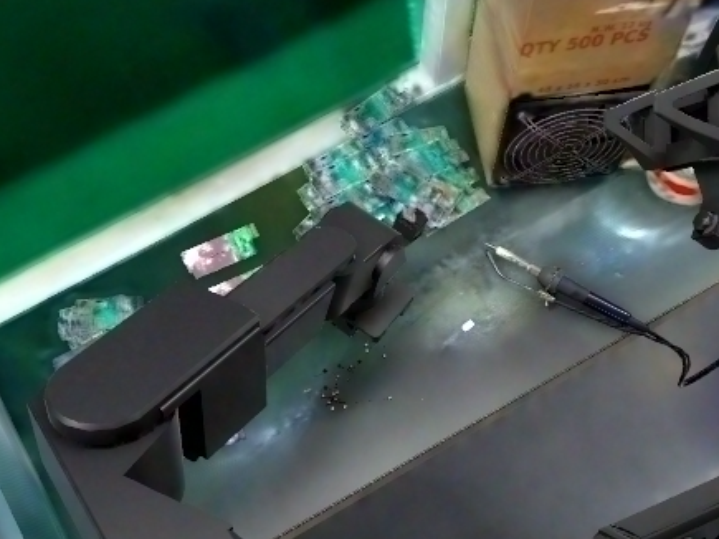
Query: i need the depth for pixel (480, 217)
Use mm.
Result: 1154mm.
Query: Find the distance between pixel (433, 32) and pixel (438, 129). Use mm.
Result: 110mm.
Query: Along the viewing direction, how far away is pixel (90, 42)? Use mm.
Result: 1288mm.
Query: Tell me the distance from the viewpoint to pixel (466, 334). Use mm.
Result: 1079mm.
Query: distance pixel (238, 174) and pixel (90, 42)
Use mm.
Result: 294mm.
